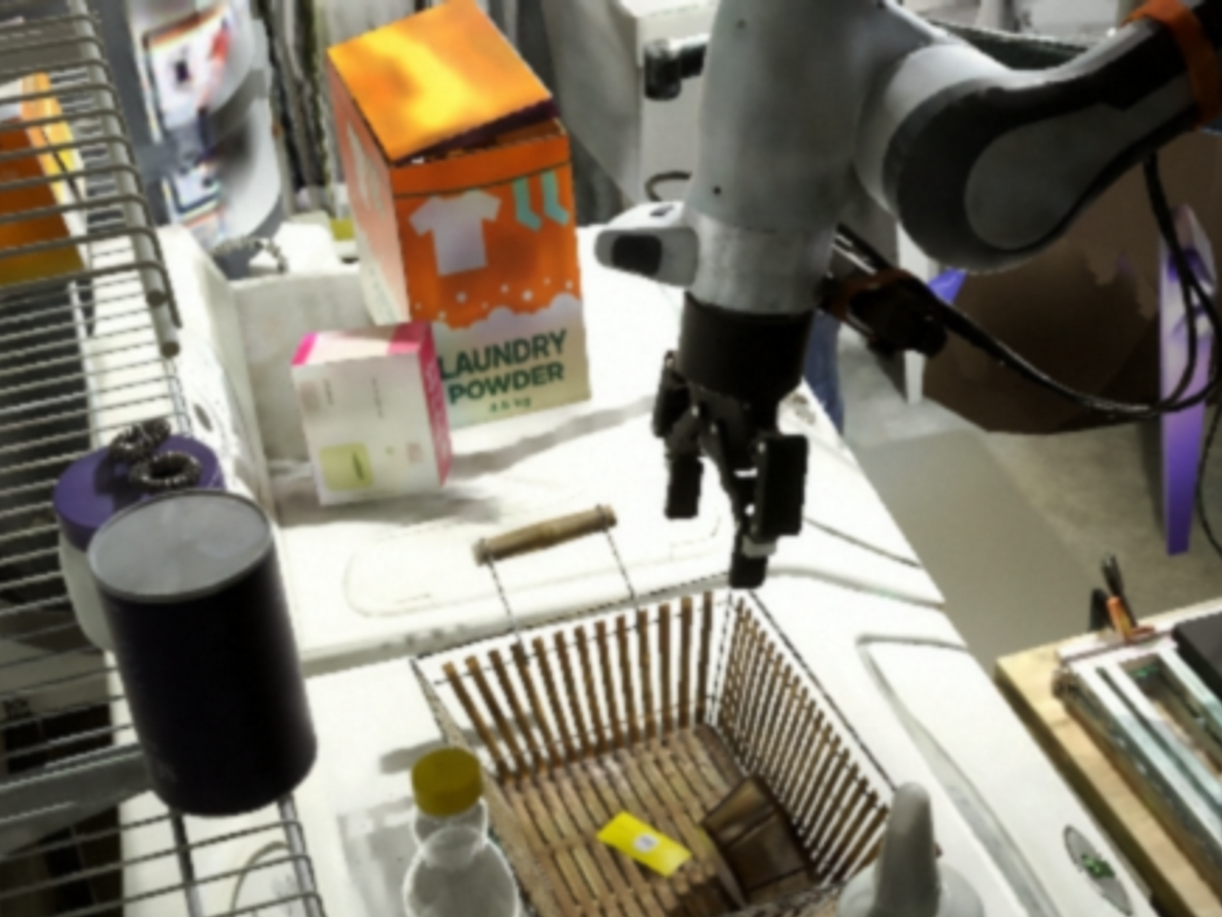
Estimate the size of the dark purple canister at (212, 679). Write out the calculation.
Physical size: about 15.9 cm
Edge pixels: (167, 494), (246, 813)
Size in the image = sqrt((246 - 167)^2 + (813 - 494)^2) = 329 px
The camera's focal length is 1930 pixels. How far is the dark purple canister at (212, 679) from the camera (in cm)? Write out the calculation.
Distance from the camera = focal length * physical size / size in the image = 1930 * 15.9 / 329 = 93.3 cm
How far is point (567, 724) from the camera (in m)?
1.453
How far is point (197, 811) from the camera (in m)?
0.937
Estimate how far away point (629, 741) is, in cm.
143.4
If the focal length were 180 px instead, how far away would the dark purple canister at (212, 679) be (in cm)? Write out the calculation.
Distance from the camera = focal length * physical size / size in the image = 180 * 15.9 / 329 = 8.7 cm
